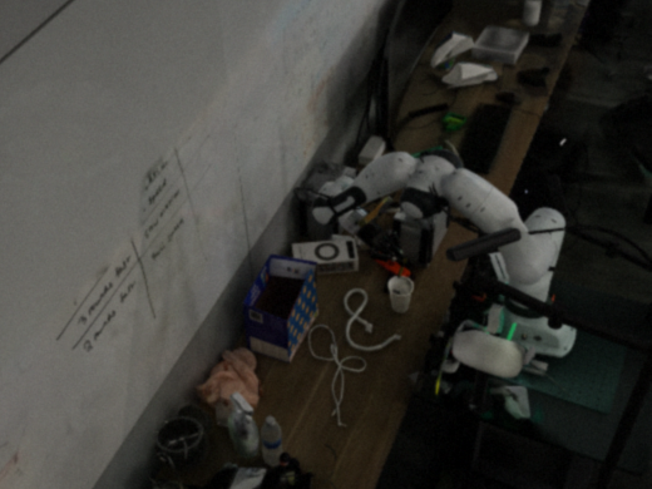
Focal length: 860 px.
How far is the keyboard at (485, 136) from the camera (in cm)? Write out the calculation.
True size ≈ 14.2 cm
Edge pixels: (470, 130), (501, 143)
Size in pixels = √((501 − 470)² + (143 − 130)²) = 34 px
Distance from the camera = focal length × true size / size in pixels = 860 × 14.2 / 34 = 359.2 cm
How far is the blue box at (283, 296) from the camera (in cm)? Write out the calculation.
True size ≈ 34.1 cm
Edge pixels: (264, 355), (297, 258)
Size in pixels = √((297 − 264)² + (355 − 258)²) = 102 px
Distance from the camera = focal length × true size / size in pixels = 860 × 34.1 / 102 = 287.5 cm
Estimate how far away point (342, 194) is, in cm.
255.7
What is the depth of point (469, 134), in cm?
356.5
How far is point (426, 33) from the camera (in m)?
3.90
